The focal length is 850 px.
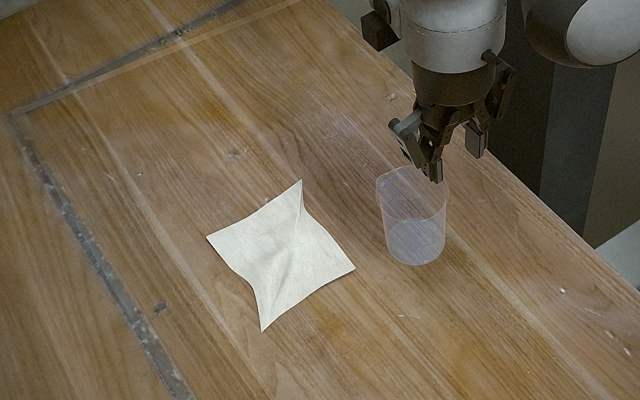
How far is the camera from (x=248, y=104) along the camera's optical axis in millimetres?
1164

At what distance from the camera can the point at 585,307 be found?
91.1cm

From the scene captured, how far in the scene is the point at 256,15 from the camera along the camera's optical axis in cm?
127.5

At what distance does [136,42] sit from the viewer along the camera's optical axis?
4.178ft

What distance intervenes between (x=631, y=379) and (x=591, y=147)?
707 mm

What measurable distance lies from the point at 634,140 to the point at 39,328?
5.373 ft

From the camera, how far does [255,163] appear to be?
1.097 metres

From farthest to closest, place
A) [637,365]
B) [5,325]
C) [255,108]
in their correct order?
[255,108], [5,325], [637,365]

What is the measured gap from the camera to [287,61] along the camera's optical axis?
120.6 centimetres

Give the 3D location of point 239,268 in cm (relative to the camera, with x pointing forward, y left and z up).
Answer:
(99.9, 9.6, -8.1)

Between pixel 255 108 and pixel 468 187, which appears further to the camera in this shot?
pixel 255 108

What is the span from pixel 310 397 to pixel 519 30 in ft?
2.233

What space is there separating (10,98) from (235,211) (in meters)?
0.423

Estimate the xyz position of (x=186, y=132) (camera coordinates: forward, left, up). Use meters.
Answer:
(1.146, 0.181, 0.091)

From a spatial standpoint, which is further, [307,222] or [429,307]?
[307,222]

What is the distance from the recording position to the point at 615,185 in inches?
81.26

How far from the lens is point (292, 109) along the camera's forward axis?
114.7 cm
